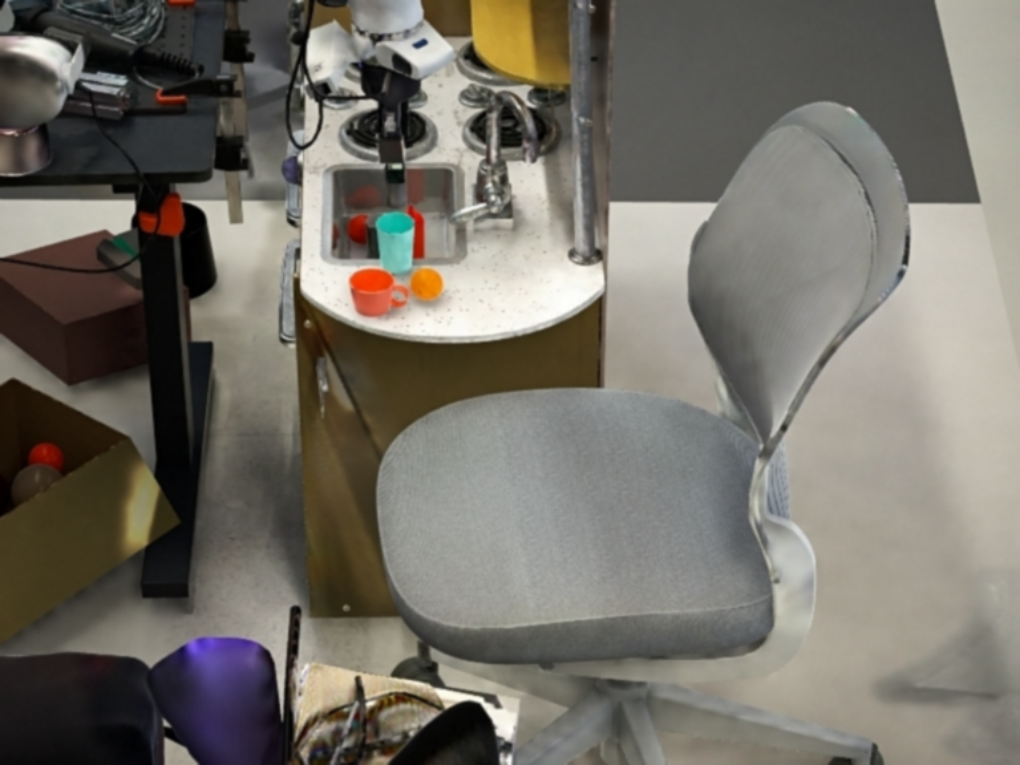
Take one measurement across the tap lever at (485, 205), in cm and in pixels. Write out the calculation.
True size ≈ 7.1 cm
Opposite edges: (459, 224), (504, 192)
Size in pixels = √((504 - 459)² + (224 - 192)²) = 55 px
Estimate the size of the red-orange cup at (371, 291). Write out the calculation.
True size ≈ 6.1 cm
Opposite edges: (352, 297), (399, 285)
Size in pixels = √((399 - 352)² + (297 - 285)²) = 49 px
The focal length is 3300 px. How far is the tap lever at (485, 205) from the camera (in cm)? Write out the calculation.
Depth = focal length × true size / size in pixels = 3300 × 7.1 / 55 = 426.0 cm
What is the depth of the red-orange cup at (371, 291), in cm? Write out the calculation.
Depth = focal length × true size / size in pixels = 3300 × 6.1 / 49 = 410.8 cm
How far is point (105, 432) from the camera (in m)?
4.570
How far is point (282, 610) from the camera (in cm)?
450.3
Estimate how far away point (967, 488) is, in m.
4.745
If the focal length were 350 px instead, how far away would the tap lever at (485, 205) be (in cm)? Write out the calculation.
Depth = focal length × true size / size in pixels = 350 × 7.1 / 55 = 45.2 cm
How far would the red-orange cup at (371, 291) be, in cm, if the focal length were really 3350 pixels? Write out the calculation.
Depth = focal length × true size / size in pixels = 3350 × 6.1 / 49 = 417.0 cm
